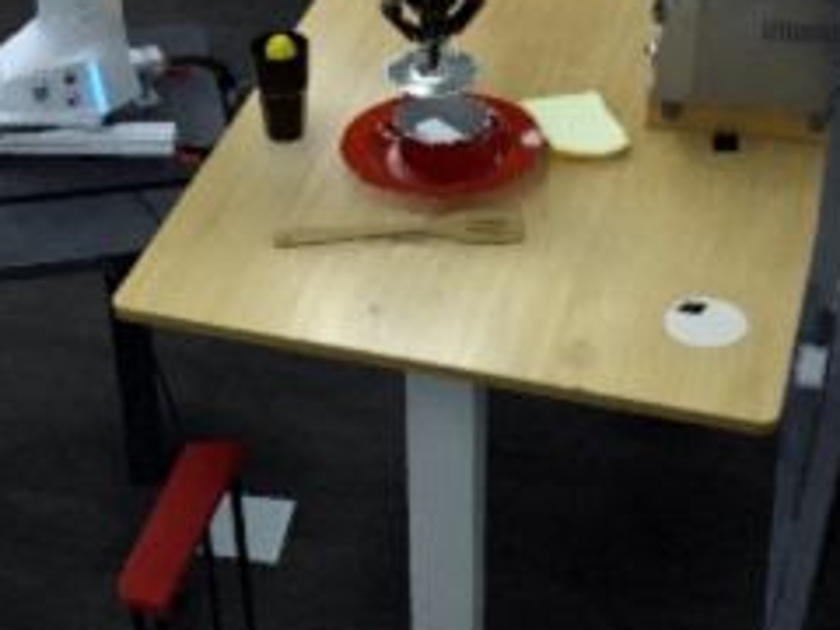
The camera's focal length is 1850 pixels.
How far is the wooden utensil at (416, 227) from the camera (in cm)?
221.7
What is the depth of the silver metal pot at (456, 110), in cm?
230.8
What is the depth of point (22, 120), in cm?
250.2
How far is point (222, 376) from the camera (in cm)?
336.0
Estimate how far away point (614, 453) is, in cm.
314.8
